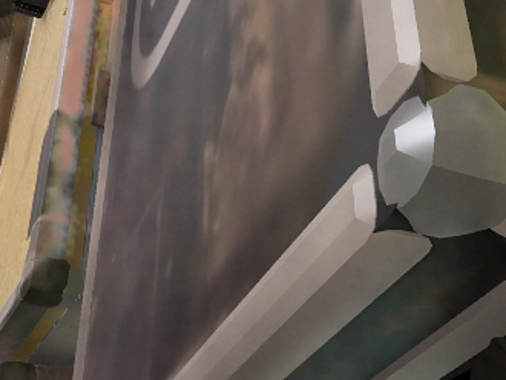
point 197,13 target offset from the gripper tips - left: 1 cm; up: 3 cm; forward: 6 cm
